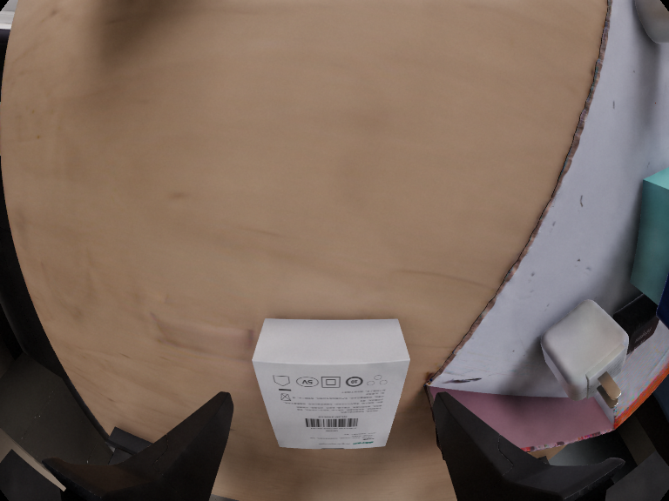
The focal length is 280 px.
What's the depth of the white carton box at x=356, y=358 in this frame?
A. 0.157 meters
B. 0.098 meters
B. 0.098 meters
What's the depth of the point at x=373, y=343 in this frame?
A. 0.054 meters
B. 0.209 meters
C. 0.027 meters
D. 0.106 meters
D. 0.106 meters
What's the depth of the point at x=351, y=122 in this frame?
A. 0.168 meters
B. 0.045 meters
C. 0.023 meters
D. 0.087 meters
D. 0.087 meters
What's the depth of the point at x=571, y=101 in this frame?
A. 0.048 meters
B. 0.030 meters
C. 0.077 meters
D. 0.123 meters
C. 0.077 meters
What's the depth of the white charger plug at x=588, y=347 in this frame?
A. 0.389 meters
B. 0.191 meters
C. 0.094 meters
C. 0.094 meters
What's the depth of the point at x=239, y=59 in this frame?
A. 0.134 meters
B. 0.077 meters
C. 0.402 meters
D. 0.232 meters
B. 0.077 meters
